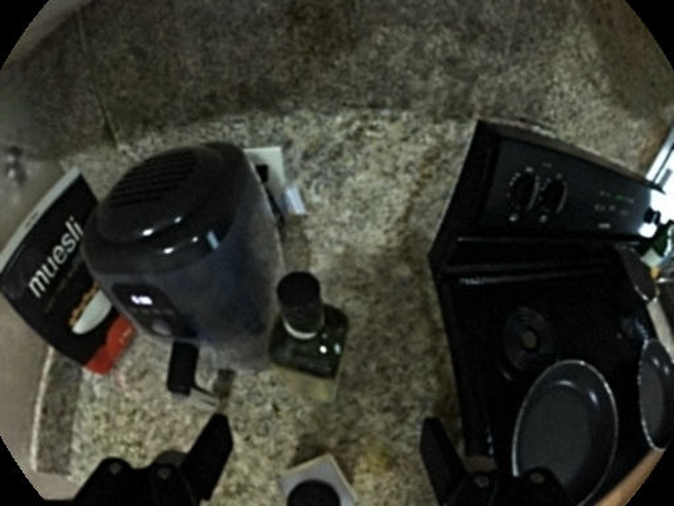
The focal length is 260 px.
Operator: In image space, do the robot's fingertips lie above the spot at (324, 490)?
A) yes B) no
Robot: A
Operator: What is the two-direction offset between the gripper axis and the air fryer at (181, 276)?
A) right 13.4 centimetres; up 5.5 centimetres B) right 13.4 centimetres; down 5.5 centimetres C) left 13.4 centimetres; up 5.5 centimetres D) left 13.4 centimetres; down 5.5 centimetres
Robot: C
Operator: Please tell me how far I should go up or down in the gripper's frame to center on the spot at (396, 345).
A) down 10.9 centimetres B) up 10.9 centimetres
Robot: A
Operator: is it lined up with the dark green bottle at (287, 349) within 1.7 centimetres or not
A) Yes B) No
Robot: B
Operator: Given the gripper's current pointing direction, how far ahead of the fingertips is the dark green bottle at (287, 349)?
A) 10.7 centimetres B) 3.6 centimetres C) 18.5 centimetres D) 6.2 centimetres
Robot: A
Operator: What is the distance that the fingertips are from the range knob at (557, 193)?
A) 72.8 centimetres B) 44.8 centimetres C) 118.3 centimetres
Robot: B
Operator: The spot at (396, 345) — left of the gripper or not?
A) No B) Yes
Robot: A
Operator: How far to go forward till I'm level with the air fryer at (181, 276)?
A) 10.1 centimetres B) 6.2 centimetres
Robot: A
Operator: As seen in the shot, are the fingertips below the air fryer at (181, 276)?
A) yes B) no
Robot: A
